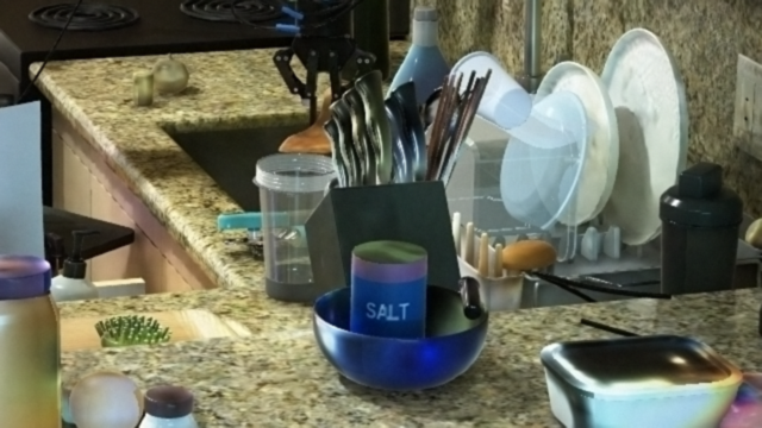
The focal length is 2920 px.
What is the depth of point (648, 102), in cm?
347.6
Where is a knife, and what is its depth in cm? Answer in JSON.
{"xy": [369, 96], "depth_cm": 313.7}
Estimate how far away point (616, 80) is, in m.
3.569
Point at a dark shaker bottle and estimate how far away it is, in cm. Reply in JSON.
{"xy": [688, 260], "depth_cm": 315.0}
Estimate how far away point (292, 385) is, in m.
2.821
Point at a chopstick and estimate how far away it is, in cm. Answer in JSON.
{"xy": [462, 106], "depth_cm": 333.5}
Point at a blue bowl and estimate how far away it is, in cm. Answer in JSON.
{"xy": [451, 337], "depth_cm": 277.8}
